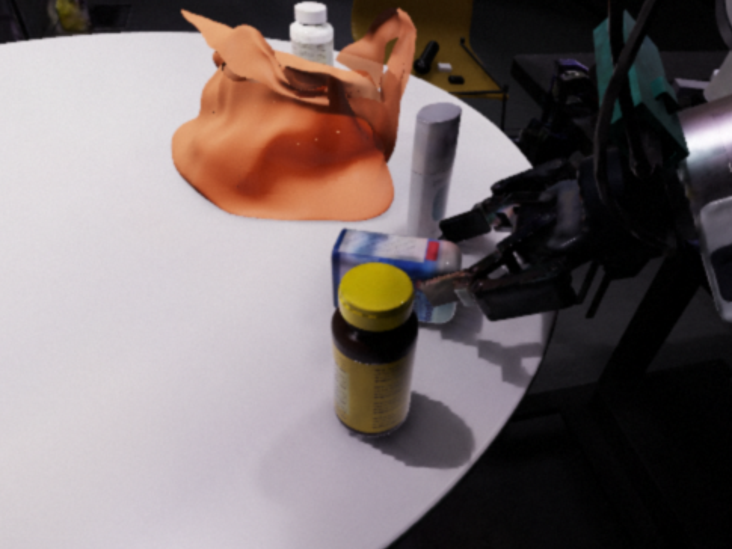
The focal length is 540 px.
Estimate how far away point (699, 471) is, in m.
1.259
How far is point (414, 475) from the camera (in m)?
0.326
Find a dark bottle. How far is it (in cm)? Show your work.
Pixel: (382, 404)
Edges: (332, 369), (413, 374)
Size in pixels = √((413 - 332)² + (374 - 369)²) = 81 px
Physical size ≈ 4.7 cm
Distance from the camera = focal length · physical size / size in pixels = 540 · 4.7 / 81 = 31.3 cm
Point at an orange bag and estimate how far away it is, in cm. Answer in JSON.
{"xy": [293, 136], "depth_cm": 47.0}
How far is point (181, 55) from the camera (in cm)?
79.9
